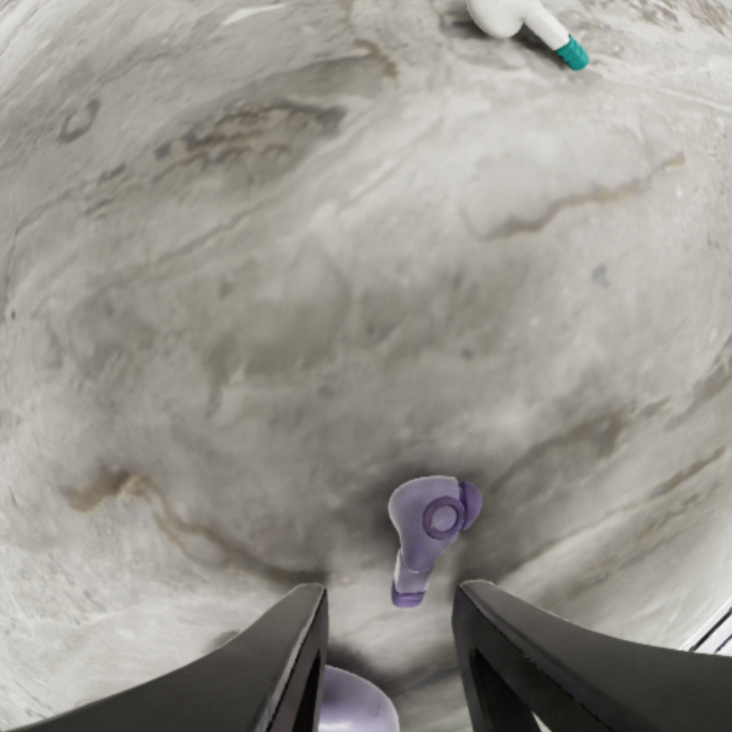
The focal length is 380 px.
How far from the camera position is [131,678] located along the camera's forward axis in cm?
7.6

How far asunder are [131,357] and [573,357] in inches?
3.47

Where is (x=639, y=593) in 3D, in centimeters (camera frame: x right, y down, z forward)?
(7.6, 6.5, 7.3)

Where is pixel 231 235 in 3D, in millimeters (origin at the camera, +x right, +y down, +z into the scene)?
(-25, -24, 64)

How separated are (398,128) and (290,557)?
8.8 cm

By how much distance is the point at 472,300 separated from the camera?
0.065 metres

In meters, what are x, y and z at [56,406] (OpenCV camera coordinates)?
(-0.072, 0.011, 0.067)

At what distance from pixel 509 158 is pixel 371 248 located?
1.32 inches

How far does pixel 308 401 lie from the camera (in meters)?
0.067

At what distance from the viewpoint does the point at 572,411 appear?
0.220 feet

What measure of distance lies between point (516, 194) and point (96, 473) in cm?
10.8

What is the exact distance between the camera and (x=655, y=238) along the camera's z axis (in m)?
0.063

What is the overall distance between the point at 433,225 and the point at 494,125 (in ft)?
0.087

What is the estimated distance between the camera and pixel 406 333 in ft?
0.215

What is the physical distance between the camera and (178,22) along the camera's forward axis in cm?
5.8

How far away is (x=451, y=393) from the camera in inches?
2.62

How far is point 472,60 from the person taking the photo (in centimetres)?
6.0

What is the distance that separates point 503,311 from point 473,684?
2.69 inches
